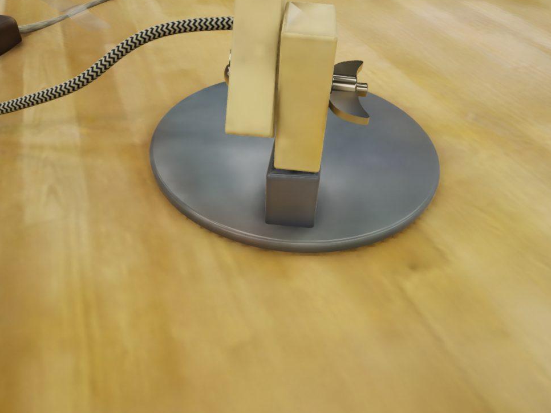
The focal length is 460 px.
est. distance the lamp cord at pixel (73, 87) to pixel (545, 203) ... 23.0 cm
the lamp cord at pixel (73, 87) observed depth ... 20.9 cm
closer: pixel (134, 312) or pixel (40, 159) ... pixel (134, 312)
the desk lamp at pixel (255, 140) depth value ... 23.3 cm
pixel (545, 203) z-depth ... 22.1 cm
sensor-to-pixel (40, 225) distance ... 19.2 cm
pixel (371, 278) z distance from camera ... 18.0 cm
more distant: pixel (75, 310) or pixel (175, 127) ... pixel (175, 127)
